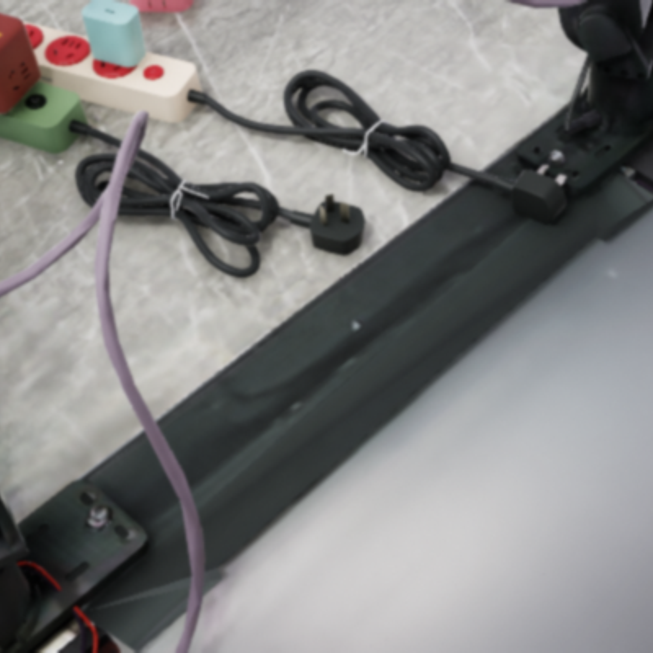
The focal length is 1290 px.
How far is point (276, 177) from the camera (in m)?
1.022
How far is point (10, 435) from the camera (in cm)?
86.2
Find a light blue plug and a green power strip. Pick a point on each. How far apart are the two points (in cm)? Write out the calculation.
Light blue plug: pixel (105, 39), depth ≈ 103.7 cm
Green power strip: pixel (64, 111), depth ≈ 102.3 cm
Offset in the image plane ≈ 6.6 cm
Depth offset = 103.7 − 102.3 = 1.4 cm
Distance = √(offset in the image plane² + depth offset²) = √(6.6² + 1.4²) = 6.7 cm
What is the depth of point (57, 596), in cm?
76.5
